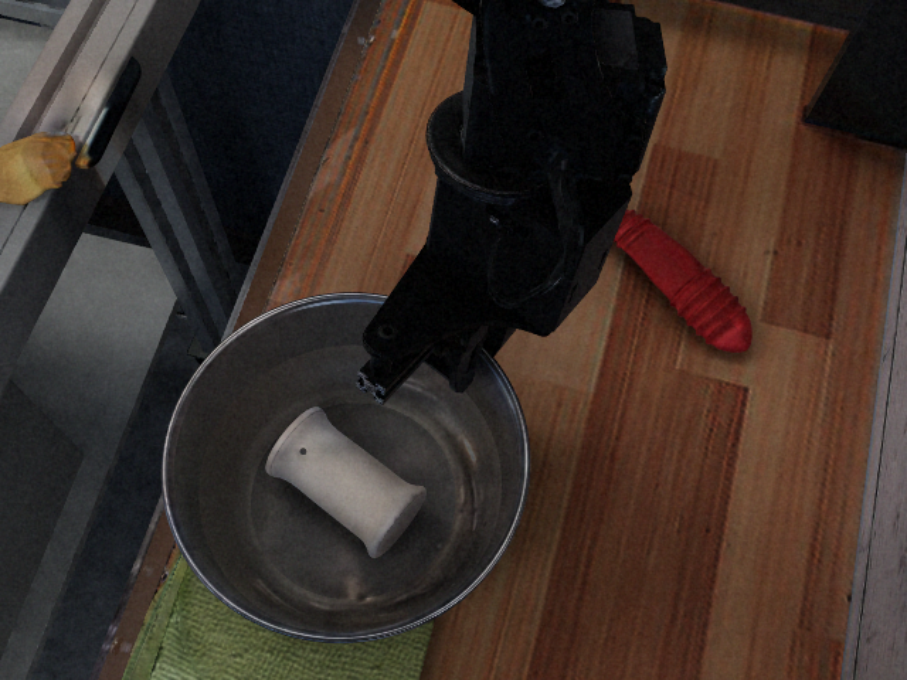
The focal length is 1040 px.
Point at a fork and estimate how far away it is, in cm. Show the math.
Pixel: (655, 250)
Endpoints: (668, 298), (702, 265)
Span in the image = sqrt((702 - 668)^2 + (298 - 265)^2) = 47 px
Physical span ≈ 2.0 cm
Depth = focal length * physical span / span in the image = 1040 * 2.0 / 47 = 44.3 cm
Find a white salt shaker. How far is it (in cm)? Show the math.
Pixel: (353, 496)
Endpoints: (285, 432), (405, 528)
Span in the image = sqrt((405 - 285)^2 + (528 - 432)^2) = 154 px
Physical span ≈ 5.5 cm
Depth = focal length * physical span / span in the image = 1040 * 5.5 / 154 = 37.1 cm
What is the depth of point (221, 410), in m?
0.373
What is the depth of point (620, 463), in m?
0.409
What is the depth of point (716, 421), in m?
0.417
